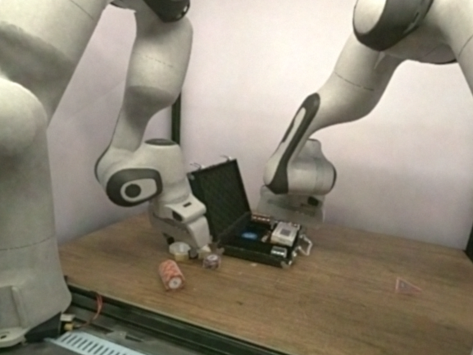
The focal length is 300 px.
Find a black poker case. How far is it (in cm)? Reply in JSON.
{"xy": [217, 194], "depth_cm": 89.5}
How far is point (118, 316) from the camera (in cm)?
55.2
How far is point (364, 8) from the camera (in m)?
0.412
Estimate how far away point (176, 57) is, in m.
0.572
